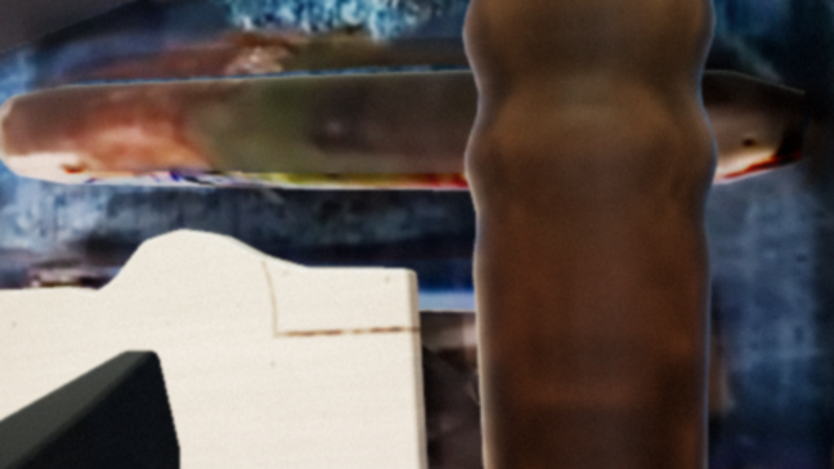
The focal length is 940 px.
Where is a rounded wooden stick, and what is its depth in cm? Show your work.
Pixel: (164, 126)
Opposite edges: (233, 78), (233, 187)
Apparent size = 187 - 78 = 109 px
Physical size ≈ 4.0 cm
Depth = focal length * physical size / apparent size = 940 * 4.0 / 109 = 34.5 cm
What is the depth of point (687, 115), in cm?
11.7
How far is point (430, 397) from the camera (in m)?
0.322
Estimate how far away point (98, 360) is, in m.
0.335
